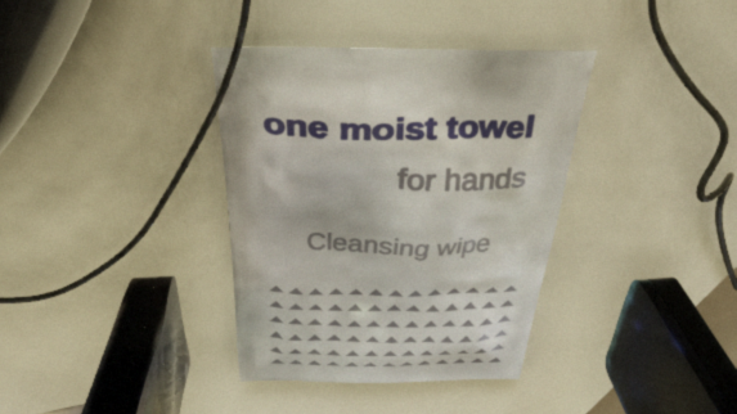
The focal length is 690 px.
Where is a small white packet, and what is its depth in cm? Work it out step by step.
Location: (419, 156)
Endpoints: (227, 213), (558, 217)
Apparent size = sqrt((558 - 227)^2 + (217 - 213)^2) = 331 px
True size: about 6.6 cm
Depth = focal length * true size / apparent size = 690 * 6.6 / 331 = 13.8 cm
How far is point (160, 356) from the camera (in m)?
0.100
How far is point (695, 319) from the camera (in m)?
0.104
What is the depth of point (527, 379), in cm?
16.5
